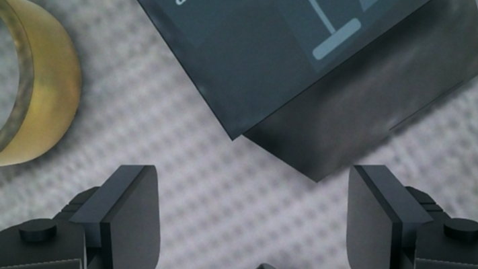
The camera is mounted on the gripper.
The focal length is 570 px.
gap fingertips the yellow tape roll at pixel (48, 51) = 19 centimeters
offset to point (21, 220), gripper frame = left by 13 centimeters, down by 7 centimeters and forward by 18 centimeters
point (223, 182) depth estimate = 30 centimeters
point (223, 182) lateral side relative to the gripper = left
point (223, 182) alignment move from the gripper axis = left by 2 centimeters and down by 5 centimeters
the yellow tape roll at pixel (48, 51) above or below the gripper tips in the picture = above
